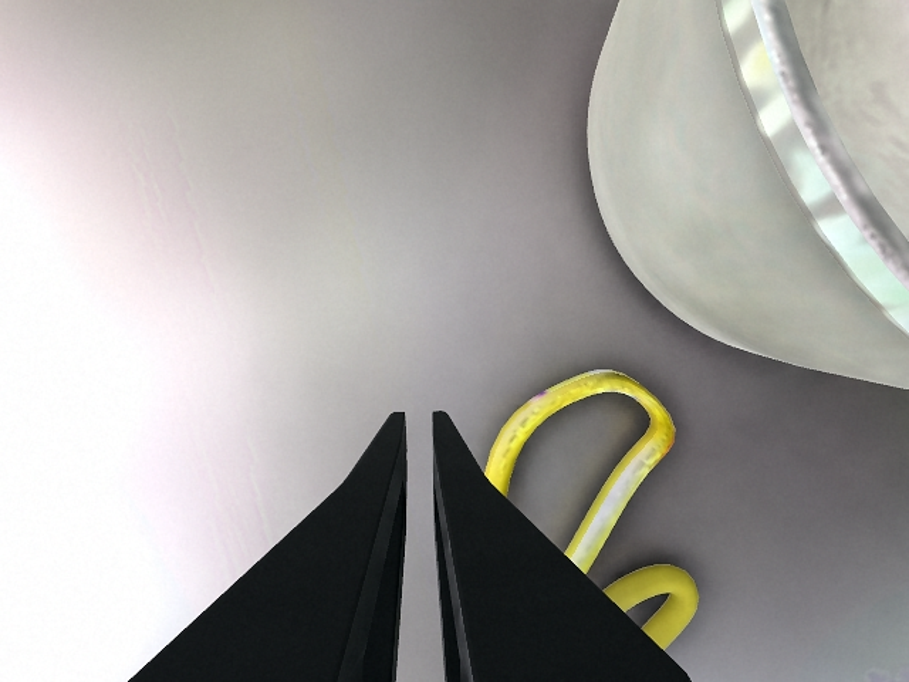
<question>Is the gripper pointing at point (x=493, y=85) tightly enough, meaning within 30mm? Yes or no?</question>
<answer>no</answer>
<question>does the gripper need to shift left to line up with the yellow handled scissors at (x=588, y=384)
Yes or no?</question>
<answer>no</answer>
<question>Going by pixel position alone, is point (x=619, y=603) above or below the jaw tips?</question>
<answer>below</answer>
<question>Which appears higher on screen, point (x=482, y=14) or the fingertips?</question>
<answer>point (x=482, y=14)</answer>
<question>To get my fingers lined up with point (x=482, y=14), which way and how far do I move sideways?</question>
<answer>23mm to the right</answer>
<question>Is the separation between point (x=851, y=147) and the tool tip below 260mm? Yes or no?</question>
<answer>yes</answer>
